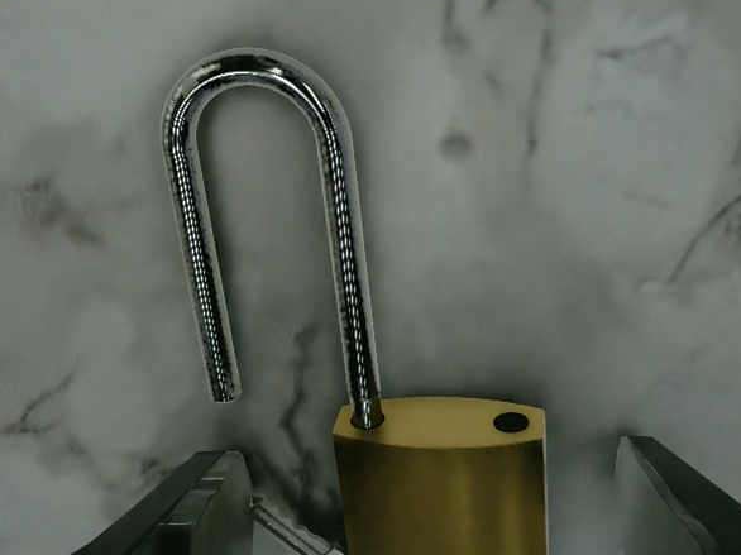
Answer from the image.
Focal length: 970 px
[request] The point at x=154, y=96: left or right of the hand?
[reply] Left, as far as I can tell.
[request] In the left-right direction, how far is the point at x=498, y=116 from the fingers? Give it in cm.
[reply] 1.0 cm to the right.
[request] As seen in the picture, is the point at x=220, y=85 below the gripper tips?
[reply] No.
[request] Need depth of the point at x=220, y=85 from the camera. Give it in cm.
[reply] It's roughly 12.1 cm from the lens.
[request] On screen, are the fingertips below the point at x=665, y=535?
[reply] No.
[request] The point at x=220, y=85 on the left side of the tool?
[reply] yes
